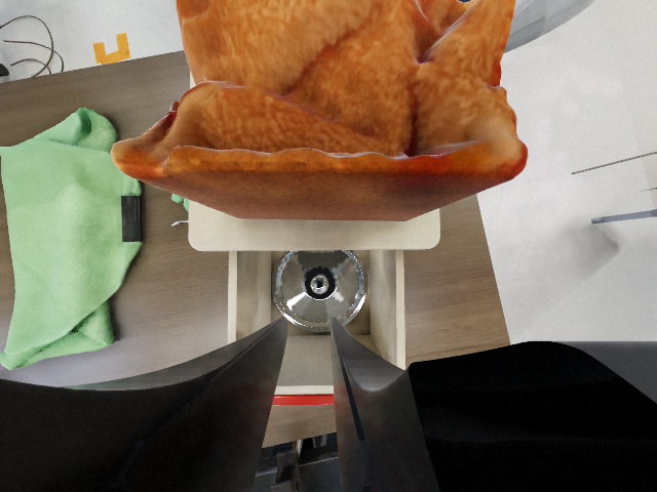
The green cloth at pixel (x=51, y=217) lies at roughly 8.3 in from the camera.
The spot at (x=334, y=65) and the spot at (x=330, y=251) differ in depth, and the closer of them is the spot at (x=334, y=65).
In this image, the depth of the spot at (x=233, y=232) is roughly 4.9 in.
Going straight from the green cloth at pixel (x=51, y=217) to the spot at (x=233, y=232) covers 9.3 in.
In camera coordinates, the spot at (x=593, y=95) has a depth of 39.1 in.
In this image, the depth of the spot at (x=170, y=330) is roughly 9.0 in.
From the viewpoint of this photo, the spot at (x=509, y=164) is 1.9 in away.
Along the camera's viewing axis, the spot at (x=263, y=43) is 2.6 in out.
